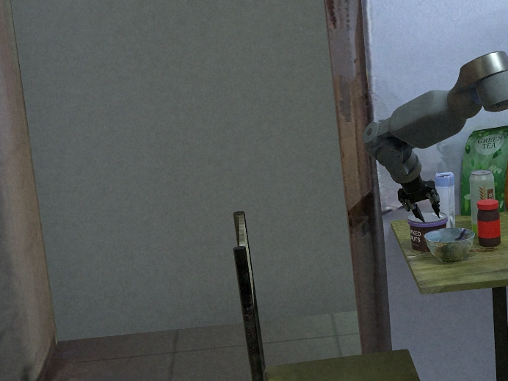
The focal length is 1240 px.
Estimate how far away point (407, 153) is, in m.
2.801
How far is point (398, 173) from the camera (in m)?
2.774
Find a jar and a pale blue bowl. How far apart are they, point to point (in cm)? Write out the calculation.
Jar: pixel (486, 238), depth: about 310.6 cm
Pale blue bowl: pixel (445, 242), depth: about 297.0 cm
Difference in the image plane: about 11.1 cm
Depth difference = 310.6 - 297.0 = 13.6 cm
Straight-line distance = sqrt(difference in the image plane^2 + depth difference^2) = sqrt(11.1^2 + 13.6^2) = 17.6 cm
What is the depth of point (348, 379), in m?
3.145
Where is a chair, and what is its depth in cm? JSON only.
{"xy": [374, 376], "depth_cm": 315.2}
